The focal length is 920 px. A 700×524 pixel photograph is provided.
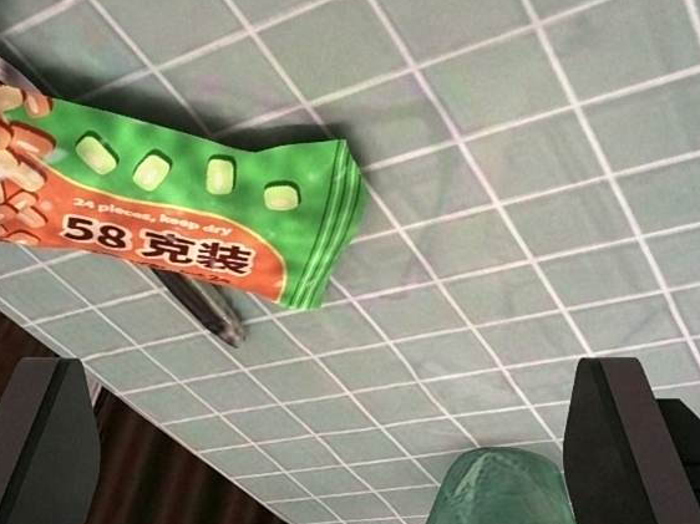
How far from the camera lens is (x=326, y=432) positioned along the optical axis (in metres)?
0.566

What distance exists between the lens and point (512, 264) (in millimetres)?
412

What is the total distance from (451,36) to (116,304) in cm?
25.6

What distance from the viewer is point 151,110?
1.226 ft

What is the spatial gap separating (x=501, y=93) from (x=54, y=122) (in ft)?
0.562

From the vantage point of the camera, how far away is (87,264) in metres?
0.467

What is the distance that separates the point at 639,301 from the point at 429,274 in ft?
0.317

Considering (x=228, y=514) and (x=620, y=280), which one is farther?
(x=228, y=514)

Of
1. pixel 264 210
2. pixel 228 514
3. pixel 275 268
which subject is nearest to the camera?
pixel 264 210

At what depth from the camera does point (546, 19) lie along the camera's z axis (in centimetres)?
30.9

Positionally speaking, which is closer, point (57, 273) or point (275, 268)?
point (275, 268)

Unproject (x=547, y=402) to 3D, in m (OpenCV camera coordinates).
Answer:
(0.107, 0.076, 0.498)

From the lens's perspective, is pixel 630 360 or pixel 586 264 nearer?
pixel 630 360

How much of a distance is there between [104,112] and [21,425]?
0.872 feet

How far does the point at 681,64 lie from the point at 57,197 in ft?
0.791

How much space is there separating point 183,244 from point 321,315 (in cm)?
10.8

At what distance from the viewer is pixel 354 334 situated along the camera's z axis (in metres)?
0.477

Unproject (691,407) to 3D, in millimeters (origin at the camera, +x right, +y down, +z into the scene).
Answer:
(178, 76, 478)

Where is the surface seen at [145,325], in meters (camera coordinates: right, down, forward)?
(-0.113, 0.035, 0.504)

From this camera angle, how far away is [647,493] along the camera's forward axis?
9.8cm

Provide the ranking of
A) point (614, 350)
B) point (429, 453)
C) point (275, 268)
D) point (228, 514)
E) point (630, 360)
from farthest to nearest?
point (228, 514), point (429, 453), point (614, 350), point (275, 268), point (630, 360)

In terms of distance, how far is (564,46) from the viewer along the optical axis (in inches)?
12.46

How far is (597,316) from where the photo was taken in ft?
1.416
